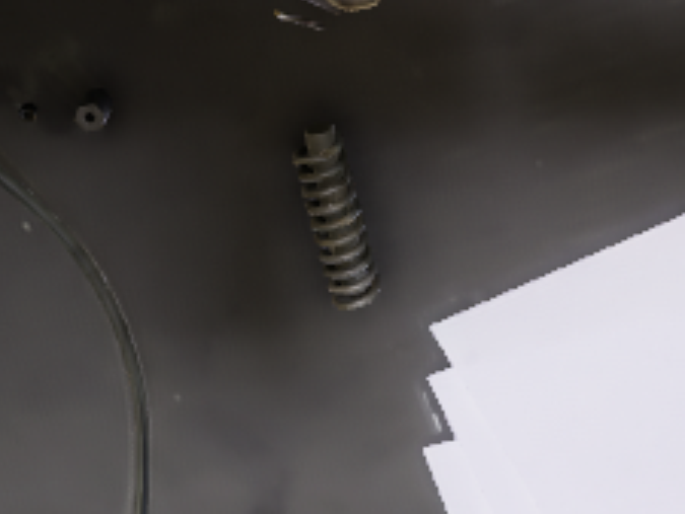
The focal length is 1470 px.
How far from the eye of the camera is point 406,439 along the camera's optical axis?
17.39 inches

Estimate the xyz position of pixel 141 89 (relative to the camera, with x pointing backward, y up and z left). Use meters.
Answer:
(-0.393, 0.045, 0.054)

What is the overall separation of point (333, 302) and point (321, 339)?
0.95 inches

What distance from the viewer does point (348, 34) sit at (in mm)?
383

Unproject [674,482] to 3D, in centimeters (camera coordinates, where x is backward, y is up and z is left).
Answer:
(-44.3, -6.7, -9.9)

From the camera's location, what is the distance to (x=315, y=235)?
1.310 ft

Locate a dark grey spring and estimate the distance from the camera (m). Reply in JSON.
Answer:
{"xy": [333, 187], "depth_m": 0.383}

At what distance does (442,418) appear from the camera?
437 millimetres

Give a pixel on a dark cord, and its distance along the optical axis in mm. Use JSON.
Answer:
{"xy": [1, 177], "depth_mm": 395}

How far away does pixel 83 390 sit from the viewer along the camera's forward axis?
0.438 metres

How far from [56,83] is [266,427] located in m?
0.121

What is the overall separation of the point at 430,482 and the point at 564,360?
59mm

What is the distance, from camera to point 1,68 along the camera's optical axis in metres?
0.391

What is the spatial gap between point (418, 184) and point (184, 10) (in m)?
0.079

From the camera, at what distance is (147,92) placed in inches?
15.47

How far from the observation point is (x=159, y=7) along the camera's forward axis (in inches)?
15.02
